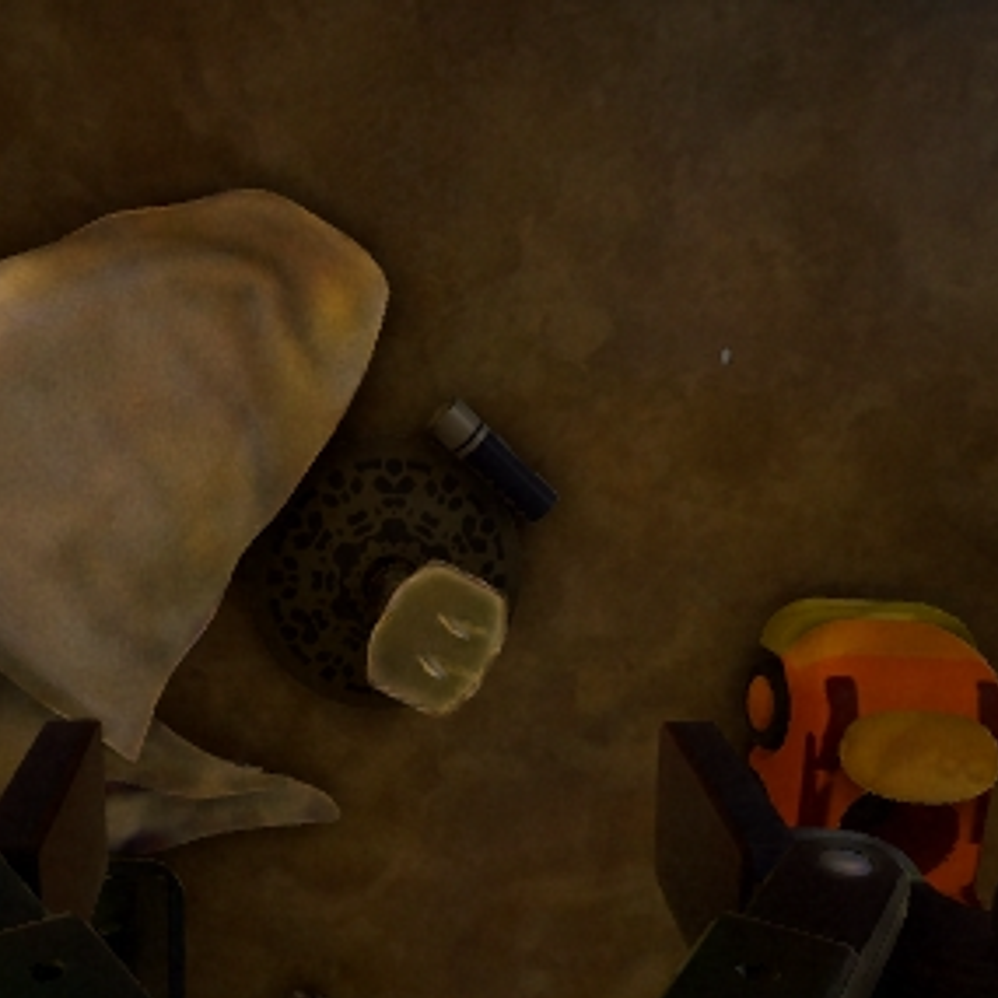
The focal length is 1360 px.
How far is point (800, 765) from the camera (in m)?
0.451
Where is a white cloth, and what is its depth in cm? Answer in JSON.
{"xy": [173, 439], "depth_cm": 41.4}
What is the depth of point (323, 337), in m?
0.444
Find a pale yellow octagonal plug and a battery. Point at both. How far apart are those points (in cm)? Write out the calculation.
Pale yellow octagonal plug: at (449, 653), depth ≈ 38.3 cm
Battery: at (523, 495), depth ≈ 45.8 cm
Offset in the image plane ≈ 5.4 cm
Depth offset = 45.8 - 38.3 = 7.5 cm
Straight-line distance = √(offset in the image plane² + depth offset²) = √(5.4² + 7.5²) = 9.2 cm
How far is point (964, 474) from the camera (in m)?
0.493
